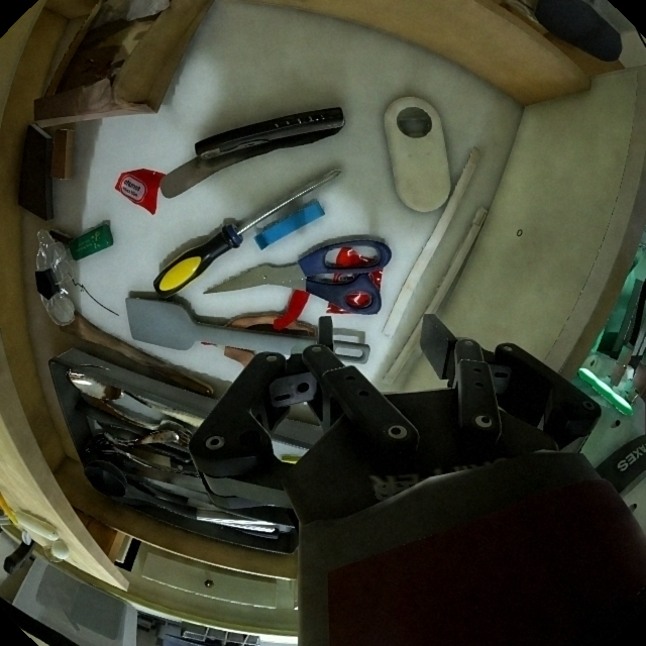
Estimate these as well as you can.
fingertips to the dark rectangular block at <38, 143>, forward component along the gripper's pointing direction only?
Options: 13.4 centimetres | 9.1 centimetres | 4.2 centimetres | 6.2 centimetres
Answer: 9.1 centimetres
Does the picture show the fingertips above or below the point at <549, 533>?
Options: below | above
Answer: above
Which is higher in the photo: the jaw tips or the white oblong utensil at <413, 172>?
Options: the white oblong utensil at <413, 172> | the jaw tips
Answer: the white oblong utensil at <413, 172>
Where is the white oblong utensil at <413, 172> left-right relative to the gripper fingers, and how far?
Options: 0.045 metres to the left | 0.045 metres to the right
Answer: 0.045 metres to the right
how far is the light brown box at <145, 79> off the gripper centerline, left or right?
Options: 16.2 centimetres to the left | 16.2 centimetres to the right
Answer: 16.2 centimetres to the left
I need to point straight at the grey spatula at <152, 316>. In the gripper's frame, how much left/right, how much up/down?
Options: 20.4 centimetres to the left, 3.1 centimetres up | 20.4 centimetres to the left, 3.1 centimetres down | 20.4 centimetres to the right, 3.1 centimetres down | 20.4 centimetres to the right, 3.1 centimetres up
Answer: 20.4 centimetres to the left, 3.1 centimetres down
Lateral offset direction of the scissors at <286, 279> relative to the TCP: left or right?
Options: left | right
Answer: left
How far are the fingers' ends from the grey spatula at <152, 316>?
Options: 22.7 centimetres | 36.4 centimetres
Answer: 22.7 centimetres
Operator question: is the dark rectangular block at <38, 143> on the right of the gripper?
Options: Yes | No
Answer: No
